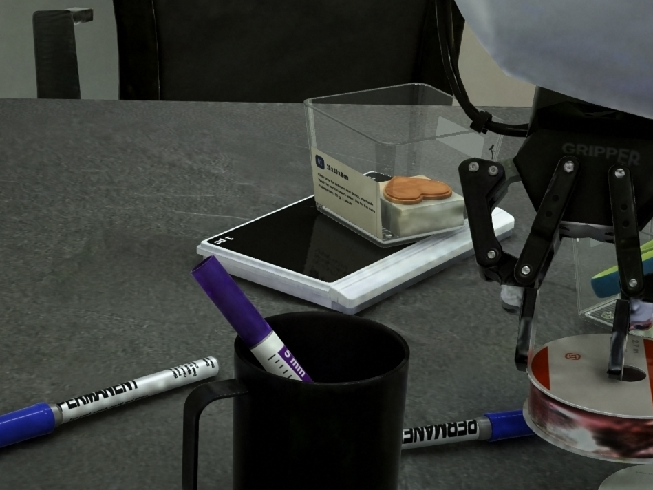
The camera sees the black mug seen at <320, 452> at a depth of 94.4 centimeters.
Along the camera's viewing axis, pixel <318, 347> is 101.1 centimeters out.
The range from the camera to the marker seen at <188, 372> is 115.5 centimeters.
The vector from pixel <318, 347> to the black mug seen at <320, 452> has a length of 8.1 centimeters.
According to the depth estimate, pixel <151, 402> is 114.1 centimeters from the camera.
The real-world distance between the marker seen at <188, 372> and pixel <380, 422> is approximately 22.9 centimeters.
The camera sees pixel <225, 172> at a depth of 149.3 centimeters.
